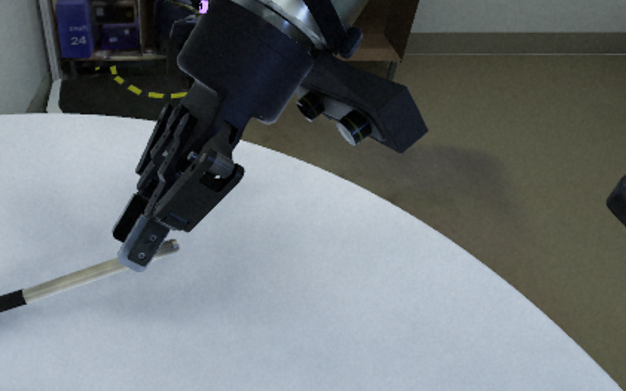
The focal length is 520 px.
Work out how far the spot at (293, 196) is from the camera's viewpoint.
A. 0.780 metres B. 0.507 metres
B.
how far away is the spot at (375, 146) from the spot at (378, 369)
A. 3.039 metres B. 1.717 metres
B.
What's the difference between how far the spot at (375, 146) is and how far the spot at (170, 308) is from the camera?
A. 1.684 metres B. 3.706 metres C. 2.498 metres
A.
Given the spot at (378, 369) and the spot at (547, 165), return the one farther from the camera.
A. the spot at (378, 369) B. the spot at (547, 165)
B.
Checking: how far is the spot at (84, 180) from my camera right now?
A. 0.129 metres B. 0.914 metres C. 0.475 metres D. 0.247 metres
C.
Depth reading at the spot at (26, 318)?
A. 0.191 metres B. 0.109 metres C. 0.585 metres D. 0.334 metres
D.
Please compute the straight-line distance between the spot at (26, 318) and the spot at (293, 196).
A. 0.060 metres B. 0.268 metres C. 0.127 metres D. 0.563 metres
B.
